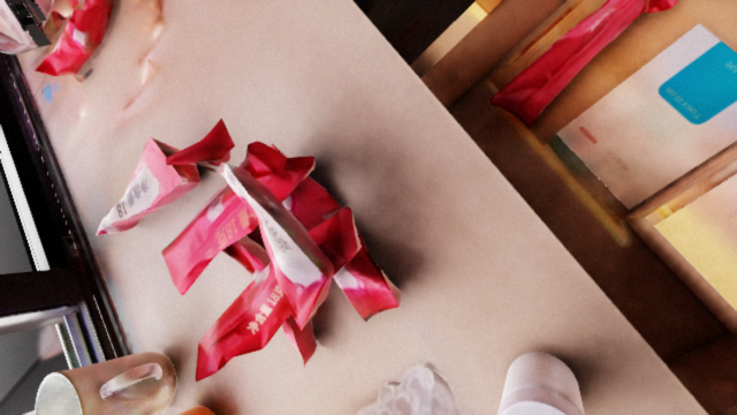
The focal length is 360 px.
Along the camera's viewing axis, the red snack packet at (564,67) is 34.8 centimetres out.
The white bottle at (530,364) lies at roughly 23.7 centimetres from the camera.
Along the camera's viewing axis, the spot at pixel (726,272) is 25.1 centimetres out.
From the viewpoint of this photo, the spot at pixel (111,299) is 48.2 centimetres away.
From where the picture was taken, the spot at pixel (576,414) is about 18.7 centimetres away.
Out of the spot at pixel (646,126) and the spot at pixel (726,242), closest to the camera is the spot at pixel (726,242).
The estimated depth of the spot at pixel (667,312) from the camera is 33.1 centimetres.
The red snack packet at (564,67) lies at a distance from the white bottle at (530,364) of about 27.4 centimetres.
